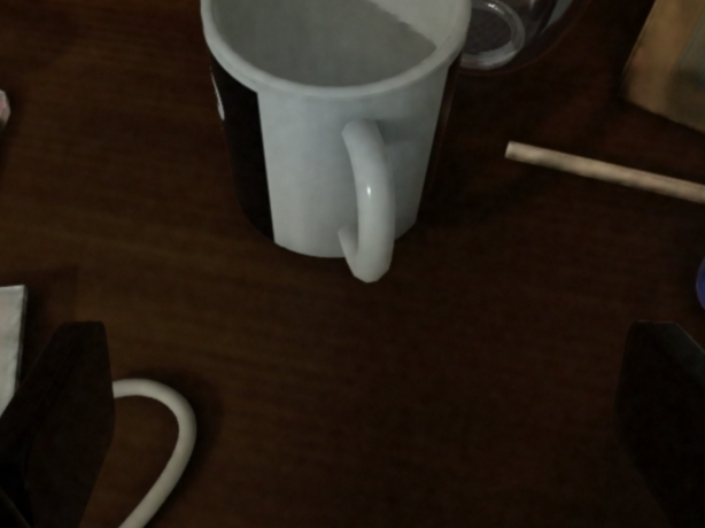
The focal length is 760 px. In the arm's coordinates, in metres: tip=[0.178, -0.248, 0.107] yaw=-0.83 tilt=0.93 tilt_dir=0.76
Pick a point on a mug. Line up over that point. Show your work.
Mug: at (354, 47)
Spot straight below the gripper: (343, 489)
Offset right in the picture ≈ 0.006 m
Offset up in the picture ≈ 0.157 m
Picture right, in the arm's axes = (cos(yaw), sin(yaw)) = (cos(-0.83), sin(-0.83)) = (0.675, -0.738)
Picture up, in the arm's axes = (-sin(yaw), cos(yaw)) = (0.738, 0.675)
Move = offset right × picture right + offset up × picture up = 0.006 × (0.675, -0.738) + 0.157 × (0.738, 0.675) = (0.120, 0.102) m
Target = tip + move = (0.178, -0.248) + (0.120, 0.102) = (0.298, -0.146) m
Length of the move = √(0.120² + 0.102²) = 0.157 m
Already lined up (within 0.02 m)? 0.157 ≥ 0.02, so no
